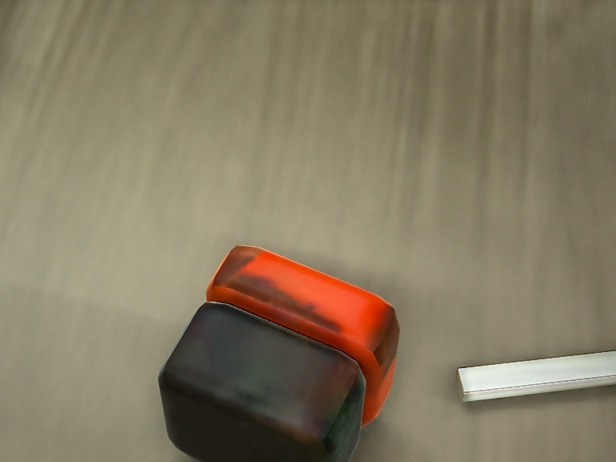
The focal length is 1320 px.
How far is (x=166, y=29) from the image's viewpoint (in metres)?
0.45

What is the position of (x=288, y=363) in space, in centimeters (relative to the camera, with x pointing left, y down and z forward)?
(0.5, 3.1, 31.2)

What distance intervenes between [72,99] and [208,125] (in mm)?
46

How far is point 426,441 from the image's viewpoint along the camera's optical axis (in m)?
0.36

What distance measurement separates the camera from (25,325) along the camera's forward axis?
0.38 metres

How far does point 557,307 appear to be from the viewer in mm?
388

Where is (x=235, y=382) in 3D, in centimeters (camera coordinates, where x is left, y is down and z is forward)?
(1.7, 3.5, 30.9)

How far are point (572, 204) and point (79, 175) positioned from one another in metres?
0.15

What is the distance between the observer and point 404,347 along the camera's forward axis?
1.242ft

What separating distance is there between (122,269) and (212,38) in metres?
0.10

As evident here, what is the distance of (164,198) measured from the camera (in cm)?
40.7

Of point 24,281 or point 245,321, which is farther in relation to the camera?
point 24,281

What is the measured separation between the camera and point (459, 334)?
0.38 meters

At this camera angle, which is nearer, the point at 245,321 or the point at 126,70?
the point at 245,321

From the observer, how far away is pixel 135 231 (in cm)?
39.9

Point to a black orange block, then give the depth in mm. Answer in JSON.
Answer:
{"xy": [249, 390], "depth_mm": 308}

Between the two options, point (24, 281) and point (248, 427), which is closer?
point (248, 427)

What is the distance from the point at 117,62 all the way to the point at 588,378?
0.18 meters
